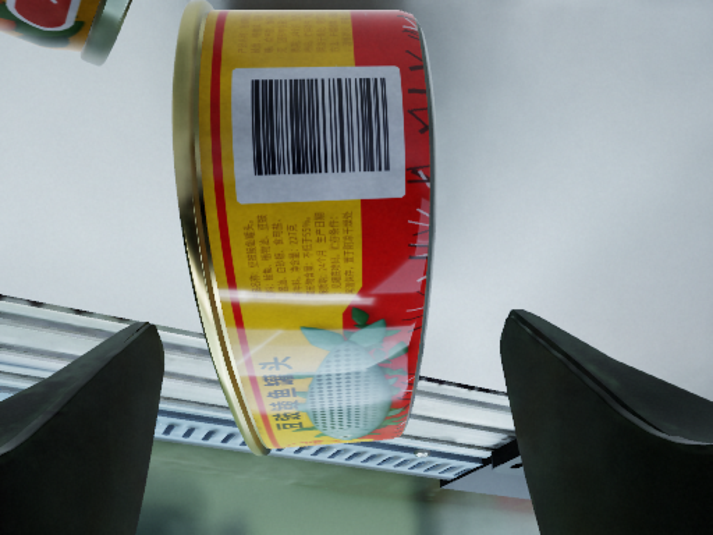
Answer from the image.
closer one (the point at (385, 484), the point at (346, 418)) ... The point at (346, 418).
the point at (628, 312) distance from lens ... 27.5cm.
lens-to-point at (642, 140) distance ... 19.1cm.
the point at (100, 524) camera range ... 11.2cm.
